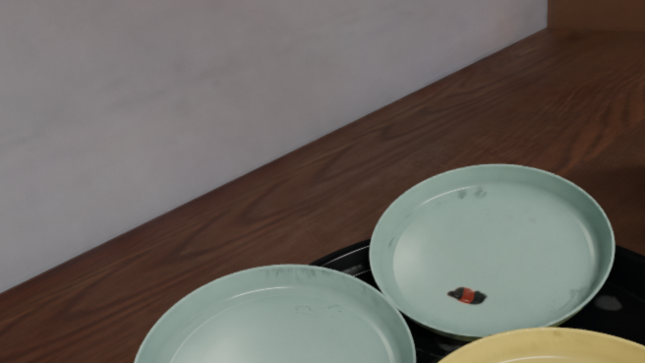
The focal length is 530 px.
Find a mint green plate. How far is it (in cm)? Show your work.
Location: (519, 272)
Opposite edges: (371, 270), (612, 229)
Size in pixels = √((612 - 371)² + (270 - 229)²) = 244 px
Real size ≈ 18.6 cm
Depth = focal length × real size / size in pixels = 530 × 18.6 / 244 = 40.4 cm
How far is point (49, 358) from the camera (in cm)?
44.6
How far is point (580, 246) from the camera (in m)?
0.41
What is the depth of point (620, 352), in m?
0.32
